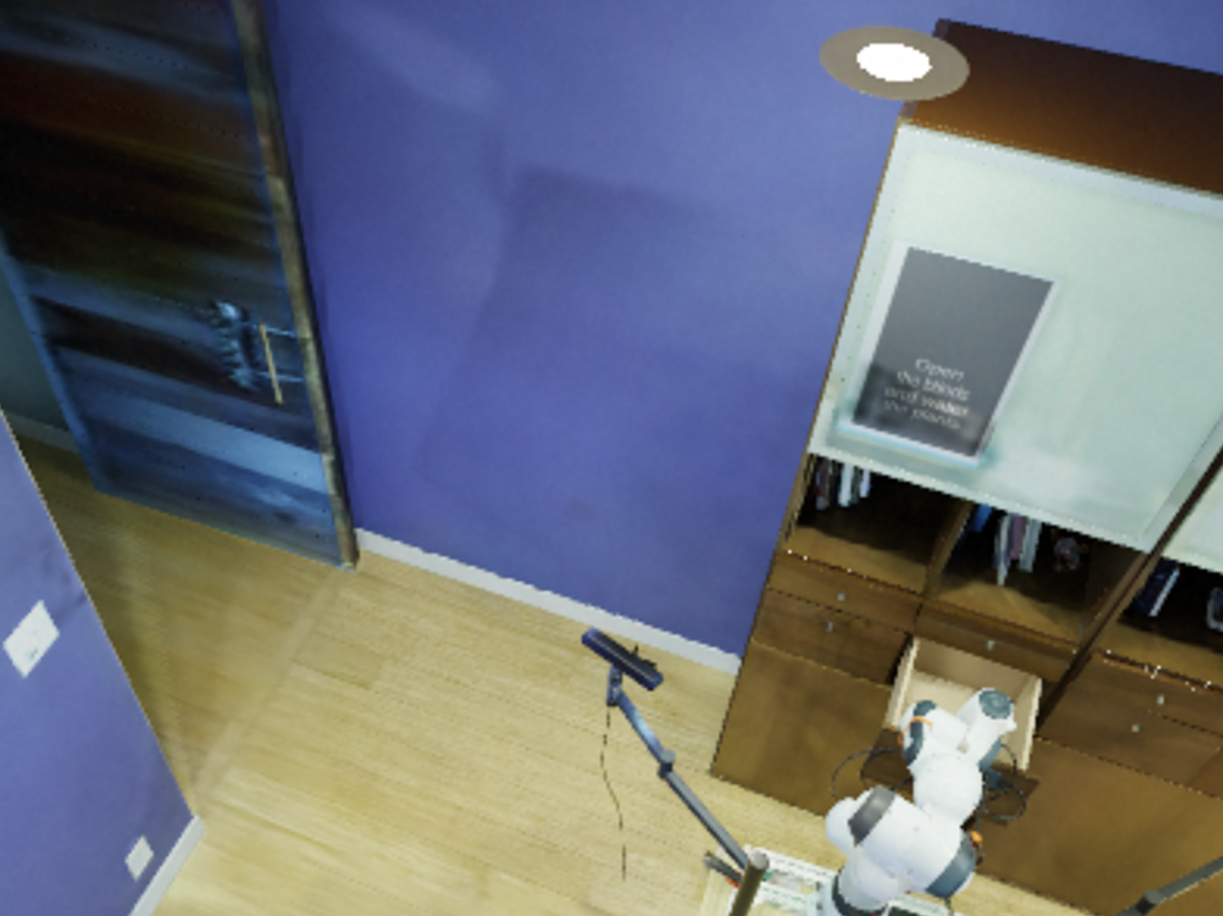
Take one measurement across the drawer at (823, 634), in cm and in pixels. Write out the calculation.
True size ≈ 34.3 cm
Opposite edges: (760, 613), (894, 658)
Apparent size = √((894 - 760)² + (658 - 613)²) = 141 px
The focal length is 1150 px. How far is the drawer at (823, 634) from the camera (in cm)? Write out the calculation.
Distance from the camera = focal length × true size / apparent size = 1150 × 34.3 / 141 = 279.8 cm
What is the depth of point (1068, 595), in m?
2.656
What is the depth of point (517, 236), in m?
2.841
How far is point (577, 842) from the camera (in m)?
3.443
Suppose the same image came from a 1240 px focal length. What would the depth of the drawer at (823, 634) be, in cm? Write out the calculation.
Distance from the camera = focal length × true size / apparent size = 1240 × 34.3 / 141 = 301.6 cm
